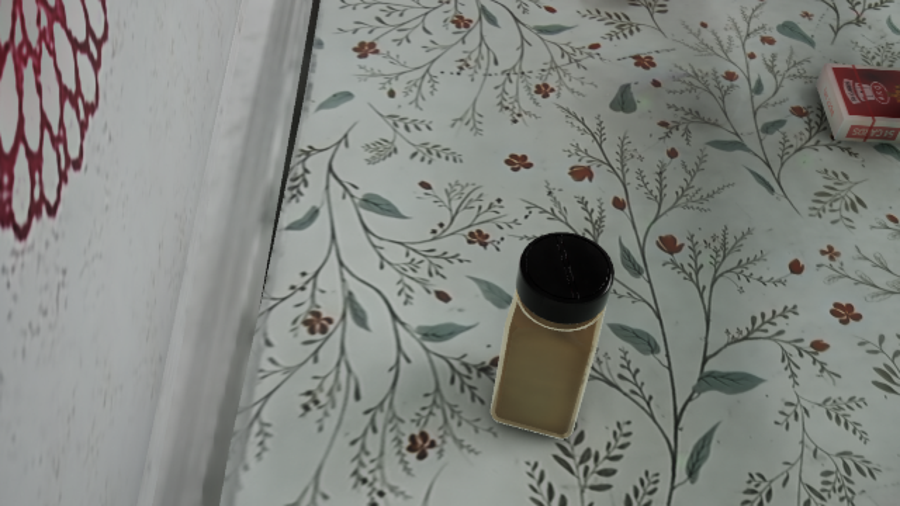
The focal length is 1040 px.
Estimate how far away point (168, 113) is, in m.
0.543
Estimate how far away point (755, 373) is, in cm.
56.0
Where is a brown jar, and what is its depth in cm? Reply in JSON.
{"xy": [525, 384], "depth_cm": 49.6}
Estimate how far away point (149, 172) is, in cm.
50.7
